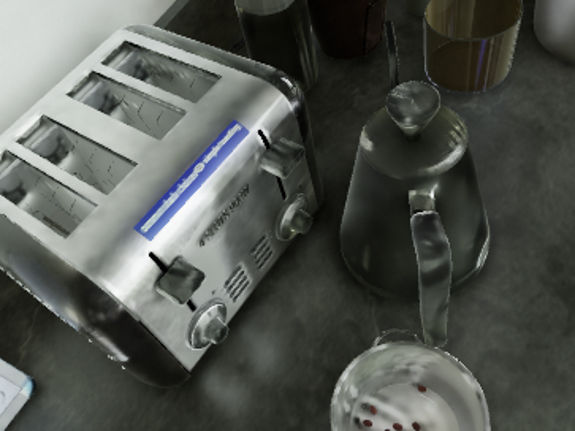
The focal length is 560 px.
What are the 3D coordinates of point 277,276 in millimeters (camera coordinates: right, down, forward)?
(-10, 65, 600)

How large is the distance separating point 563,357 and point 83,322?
1.336ft

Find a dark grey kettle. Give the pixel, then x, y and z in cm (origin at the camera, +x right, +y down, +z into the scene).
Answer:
(422,225), at (10.3, 0.8, 43.7)

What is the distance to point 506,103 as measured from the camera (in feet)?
2.224

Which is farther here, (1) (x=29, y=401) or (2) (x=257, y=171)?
(1) (x=29, y=401)

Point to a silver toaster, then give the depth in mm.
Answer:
(220, 175), 464 mm

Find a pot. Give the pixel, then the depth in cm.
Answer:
(450, 415), 48.8 cm

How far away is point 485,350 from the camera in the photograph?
1.695ft

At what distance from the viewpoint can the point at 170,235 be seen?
439 mm

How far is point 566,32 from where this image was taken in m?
0.668

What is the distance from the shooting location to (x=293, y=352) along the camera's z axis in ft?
1.798

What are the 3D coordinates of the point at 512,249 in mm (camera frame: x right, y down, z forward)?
(224, 34, 569)

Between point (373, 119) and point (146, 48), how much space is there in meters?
0.238

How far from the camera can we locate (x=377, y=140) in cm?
47.5

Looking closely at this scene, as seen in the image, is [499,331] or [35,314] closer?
[499,331]

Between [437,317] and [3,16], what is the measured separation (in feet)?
1.627

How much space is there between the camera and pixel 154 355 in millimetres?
483

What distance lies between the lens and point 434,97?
1.423ft

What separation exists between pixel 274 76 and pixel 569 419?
38.2cm
